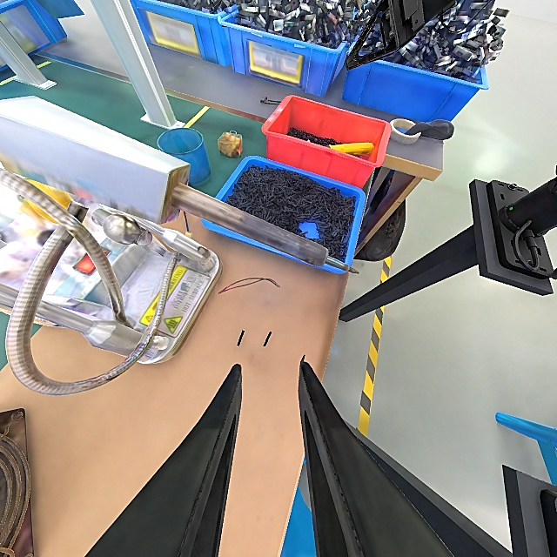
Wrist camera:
> Compare the depth of pixel 28,513 and the red tray seen at 295,111. Which is farther?
Seen from the camera, of pixel 28,513 and the red tray seen at 295,111 the further one is the red tray seen at 295,111.
> Determine the distance from the red tray seen at 295,111 to pixel 464,60.
The straight-line distance between the red tray seen at 295,111 and pixel 464,60 is 37.7 cm.
> Estimate, in the real 3D scene, the distance from pixel 493,277 to pixel 194,253.
The straight-line distance between pixel 493,277 and pixel 194,253 is 43.4 cm.
> Need depth of pixel 493,277 from the camera.
In this image, the depth of pixel 493,277 is roughly 28.2 cm.
